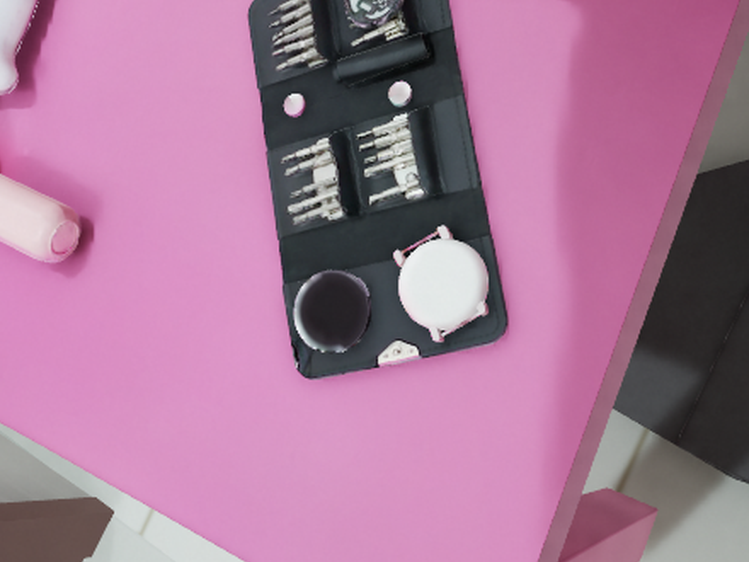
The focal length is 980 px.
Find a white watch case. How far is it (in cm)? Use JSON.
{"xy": [441, 290], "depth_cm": 44.1}
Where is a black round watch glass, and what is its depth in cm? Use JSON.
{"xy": [319, 309], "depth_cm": 46.7}
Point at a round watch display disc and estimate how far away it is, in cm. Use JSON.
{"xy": [378, 0], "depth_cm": 48.0}
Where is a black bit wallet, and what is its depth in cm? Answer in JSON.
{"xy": [390, 188], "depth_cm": 46.9}
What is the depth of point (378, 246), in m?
0.467
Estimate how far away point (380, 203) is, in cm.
46.9
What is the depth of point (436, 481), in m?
0.439
